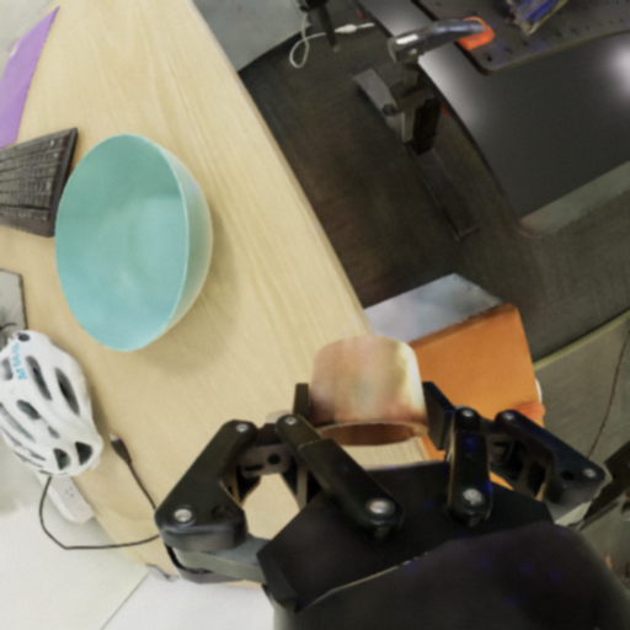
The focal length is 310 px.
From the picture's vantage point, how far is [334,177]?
91.4cm

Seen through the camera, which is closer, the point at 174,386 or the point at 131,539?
the point at 174,386

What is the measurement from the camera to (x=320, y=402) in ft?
0.461

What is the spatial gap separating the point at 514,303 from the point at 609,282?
401 millimetres

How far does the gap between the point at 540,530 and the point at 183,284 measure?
0.199m

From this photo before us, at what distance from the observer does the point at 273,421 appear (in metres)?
0.125

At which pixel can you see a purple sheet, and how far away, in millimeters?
[14, 124], 299 millimeters

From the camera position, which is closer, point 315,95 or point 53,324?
point 53,324

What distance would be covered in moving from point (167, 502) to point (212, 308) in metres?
0.211

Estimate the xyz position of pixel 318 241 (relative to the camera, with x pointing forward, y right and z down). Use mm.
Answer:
(227, 2, -54)

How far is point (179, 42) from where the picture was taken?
0.211 m

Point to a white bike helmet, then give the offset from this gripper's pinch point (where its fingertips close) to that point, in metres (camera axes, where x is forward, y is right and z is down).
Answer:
(52,384), offset (0.118, -0.351, 0.042)

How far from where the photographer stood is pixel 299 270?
23.6cm

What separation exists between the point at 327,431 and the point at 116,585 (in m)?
0.784

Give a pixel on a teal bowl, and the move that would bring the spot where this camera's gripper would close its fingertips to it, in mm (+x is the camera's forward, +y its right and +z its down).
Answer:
[117,295], offset (98, -220, -62)

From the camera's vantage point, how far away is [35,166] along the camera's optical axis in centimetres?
27.3

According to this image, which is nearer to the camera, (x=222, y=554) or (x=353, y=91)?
(x=222, y=554)

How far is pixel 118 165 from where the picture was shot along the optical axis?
0.218m

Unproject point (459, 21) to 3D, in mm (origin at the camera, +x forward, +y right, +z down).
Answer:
(159, 120, -244)

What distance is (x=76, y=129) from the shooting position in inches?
10.01
